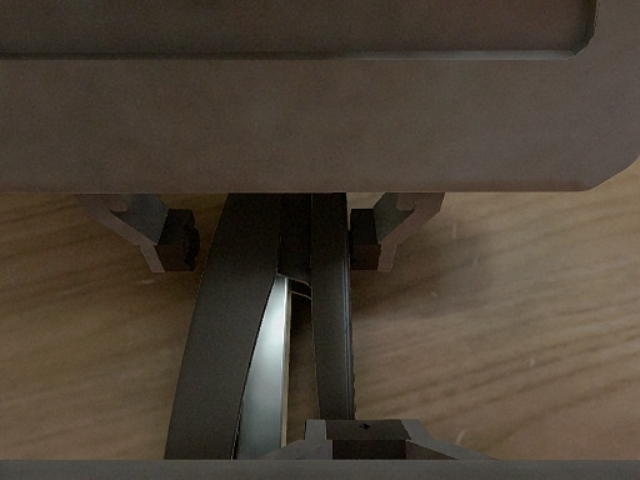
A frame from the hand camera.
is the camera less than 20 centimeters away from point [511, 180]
Yes.
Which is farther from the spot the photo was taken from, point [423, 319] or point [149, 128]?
point [423, 319]
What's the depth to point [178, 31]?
Its depth is about 8.8 centimeters.
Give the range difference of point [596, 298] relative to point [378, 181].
Roughly 6.5 centimeters farther from the camera.
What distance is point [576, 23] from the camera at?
8.7 centimeters, roughly.
